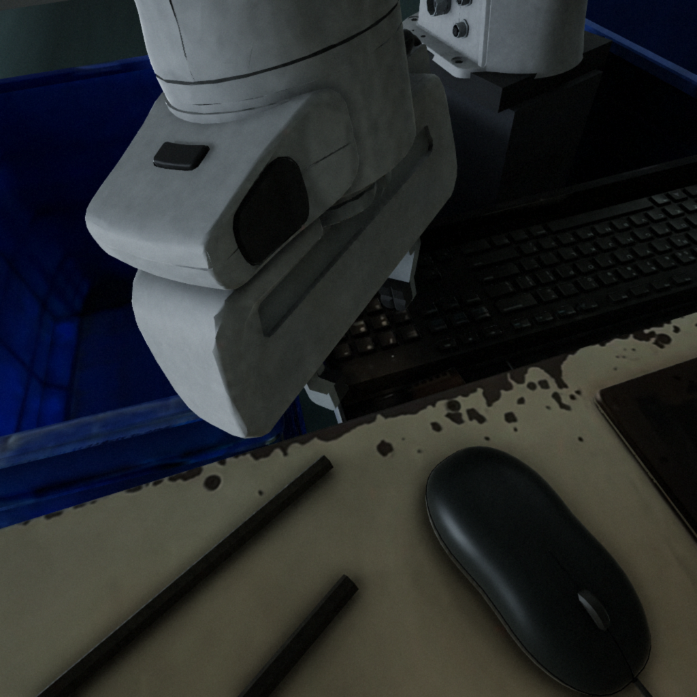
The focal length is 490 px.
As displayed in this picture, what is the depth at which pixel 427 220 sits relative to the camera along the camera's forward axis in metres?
0.271

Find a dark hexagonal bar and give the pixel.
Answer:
[302,483]

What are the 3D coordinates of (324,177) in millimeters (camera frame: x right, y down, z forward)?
(-8, -55, 159)

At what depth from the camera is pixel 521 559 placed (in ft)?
0.722

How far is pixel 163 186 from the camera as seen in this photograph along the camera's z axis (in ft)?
0.493

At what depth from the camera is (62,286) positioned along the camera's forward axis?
0.939 meters

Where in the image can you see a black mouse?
[546, 570]

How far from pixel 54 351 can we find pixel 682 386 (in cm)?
99.9

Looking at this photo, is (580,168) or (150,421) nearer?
(150,421)

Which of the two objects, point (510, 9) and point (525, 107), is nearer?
point (510, 9)

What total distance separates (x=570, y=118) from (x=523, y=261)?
0.826 feet

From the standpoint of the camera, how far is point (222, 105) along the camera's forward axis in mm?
150

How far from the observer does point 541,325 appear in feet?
1.361

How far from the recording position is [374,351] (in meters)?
0.408

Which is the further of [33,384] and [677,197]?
[33,384]

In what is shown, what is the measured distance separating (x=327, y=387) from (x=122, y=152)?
717mm

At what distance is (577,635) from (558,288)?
301mm

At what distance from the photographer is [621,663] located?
0.206 m

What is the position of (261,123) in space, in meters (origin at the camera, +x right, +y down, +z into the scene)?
(-0.026, -0.067, 0.146)
